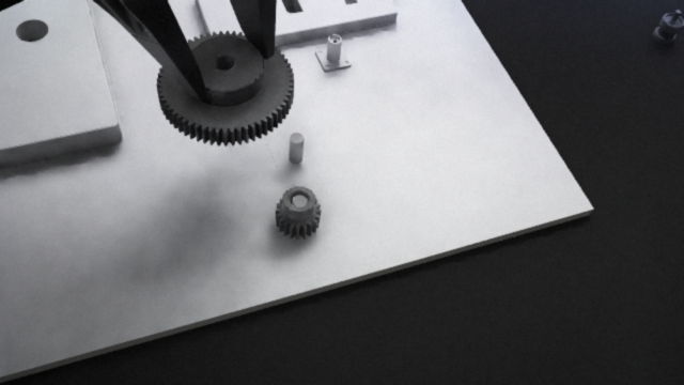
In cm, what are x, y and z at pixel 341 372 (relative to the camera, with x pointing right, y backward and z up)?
(0.0, -32.8, -8.3)

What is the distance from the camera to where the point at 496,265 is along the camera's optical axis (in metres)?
0.367

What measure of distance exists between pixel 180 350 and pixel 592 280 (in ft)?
0.683

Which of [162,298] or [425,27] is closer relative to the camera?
[162,298]

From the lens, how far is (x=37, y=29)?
41.4cm

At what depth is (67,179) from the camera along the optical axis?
0.367 meters

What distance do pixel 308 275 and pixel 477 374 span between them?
92 mm

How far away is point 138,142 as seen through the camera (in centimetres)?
38.3

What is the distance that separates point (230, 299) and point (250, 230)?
0.039 meters

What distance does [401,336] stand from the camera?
341 mm

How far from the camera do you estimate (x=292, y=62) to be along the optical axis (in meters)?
0.426

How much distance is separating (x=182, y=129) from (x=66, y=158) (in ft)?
0.287

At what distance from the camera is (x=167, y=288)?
33.8 centimetres

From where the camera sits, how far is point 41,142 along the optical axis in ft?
1.188

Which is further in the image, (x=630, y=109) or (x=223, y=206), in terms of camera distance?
(x=630, y=109)

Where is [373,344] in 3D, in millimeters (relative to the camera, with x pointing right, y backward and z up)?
(15, -337, -72)

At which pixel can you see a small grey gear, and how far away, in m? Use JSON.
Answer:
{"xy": [294, 221], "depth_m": 0.351}

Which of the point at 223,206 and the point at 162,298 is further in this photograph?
the point at 223,206
